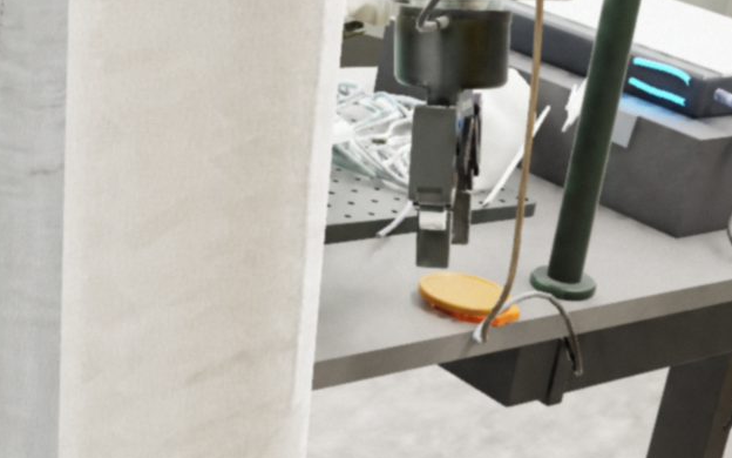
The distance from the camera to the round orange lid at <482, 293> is 45 inches.
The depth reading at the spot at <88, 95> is 18 inches.
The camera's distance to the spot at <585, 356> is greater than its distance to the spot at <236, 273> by 36 inches.
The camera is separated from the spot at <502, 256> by 49 inches.
